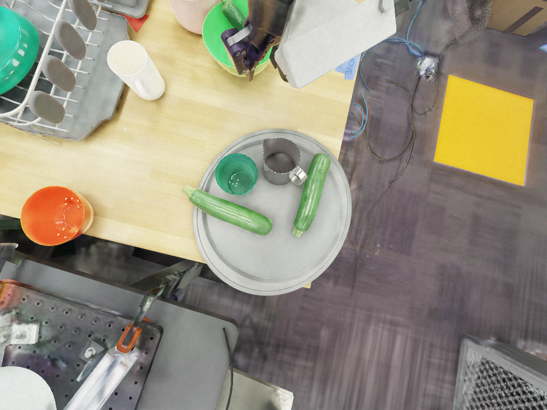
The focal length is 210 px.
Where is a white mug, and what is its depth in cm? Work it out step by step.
Pixel: (136, 64)
Opposite edges: (125, 82), (150, 57)
Size in pixels = √((150 − 125)² + (82 − 57)²) = 35 px
True size ≈ 6.7 cm
Depth = focal length × true size ÷ size in pixels = 210 × 6.7 ÷ 35 = 40.2 cm
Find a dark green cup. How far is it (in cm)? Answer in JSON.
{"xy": [228, 174], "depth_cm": 43.1}
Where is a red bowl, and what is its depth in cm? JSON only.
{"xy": [70, 216], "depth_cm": 42.3}
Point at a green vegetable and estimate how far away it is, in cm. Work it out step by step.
Pixel: (321, 160)
Opposite edges: (299, 236), (323, 152)
Size in pixels = √((323 − 299)² + (236 − 152)²) = 87 px
True size ≈ 18.0 cm
Depth = focal length × true size ÷ size in pixels = 210 × 18.0 ÷ 87 = 43.4 cm
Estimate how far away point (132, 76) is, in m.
0.379
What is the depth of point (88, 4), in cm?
35.6
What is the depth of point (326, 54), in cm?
19.6
